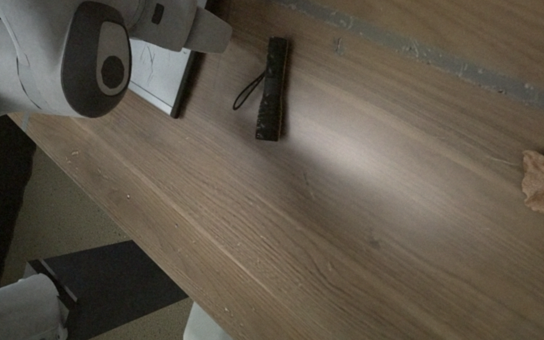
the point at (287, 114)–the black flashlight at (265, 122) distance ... 1.4 inches
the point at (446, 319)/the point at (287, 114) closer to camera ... The point at (446, 319)
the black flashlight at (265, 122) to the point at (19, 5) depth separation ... 7.2 inches
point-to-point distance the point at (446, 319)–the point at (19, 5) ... 20.2 inches
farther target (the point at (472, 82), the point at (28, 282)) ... The point at (28, 282)
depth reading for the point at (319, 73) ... 20.4 inches
